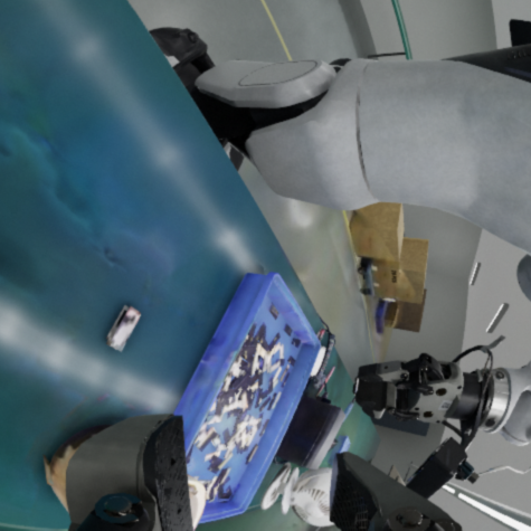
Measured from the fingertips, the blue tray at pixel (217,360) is 230 millimeters away.
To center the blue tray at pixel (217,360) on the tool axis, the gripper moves 37 millimeters to the left and 12 millimeters down.
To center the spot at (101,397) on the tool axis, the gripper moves 133 millimeters to the left and 33 millimeters down.
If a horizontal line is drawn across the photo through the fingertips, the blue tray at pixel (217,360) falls above it.
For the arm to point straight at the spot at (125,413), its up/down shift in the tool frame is 56 millimeters down.
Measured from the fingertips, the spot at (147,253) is 205 millimeters away.
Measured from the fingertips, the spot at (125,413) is 209 millimeters away.
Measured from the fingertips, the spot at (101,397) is 194 millimeters away.
